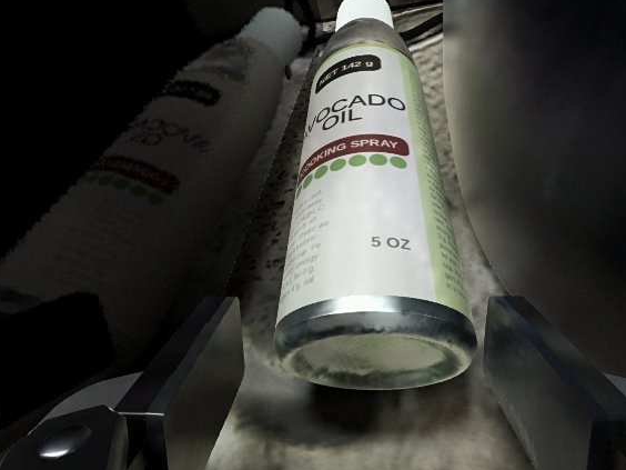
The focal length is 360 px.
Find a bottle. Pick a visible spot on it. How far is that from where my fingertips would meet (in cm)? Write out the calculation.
Where the fingertips would meet: at (363, 322), depth ≈ 9.2 cm
Bottle: at (373, 286), depth ≈ 7.6 cm
Ahead = object depth - fingertip depth = 7.6 - 9.2 = -1.6 cm
Right of the fingertips ≈ 0.2 cm
Down from the fingertips ≈ -1.3 cm
Total distance = √(ahead² + right² + down²) = √((-1.6)² + 0.2² + (-1.3)²) = 2.1 cm
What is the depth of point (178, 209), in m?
0.099
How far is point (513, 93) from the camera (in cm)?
7.6
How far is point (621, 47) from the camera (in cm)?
4.8
